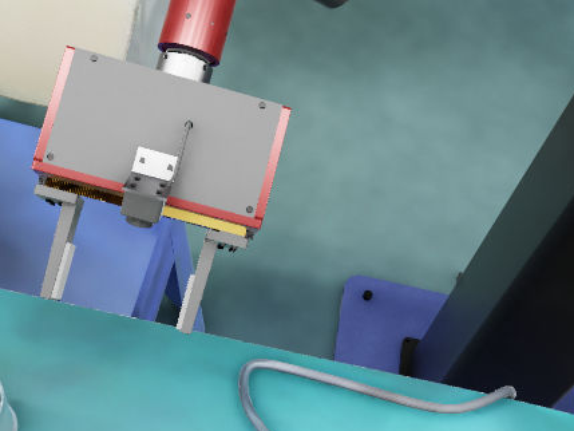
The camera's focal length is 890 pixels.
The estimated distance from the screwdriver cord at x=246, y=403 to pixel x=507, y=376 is 0.65m.
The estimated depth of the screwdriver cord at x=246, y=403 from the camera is 0.63m.
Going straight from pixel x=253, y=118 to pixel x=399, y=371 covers 0.97m.
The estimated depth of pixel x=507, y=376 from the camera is 1.18m.
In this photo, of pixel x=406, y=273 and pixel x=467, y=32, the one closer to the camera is pixel x=406, y=273.
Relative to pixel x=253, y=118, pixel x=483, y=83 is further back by 1.36m.
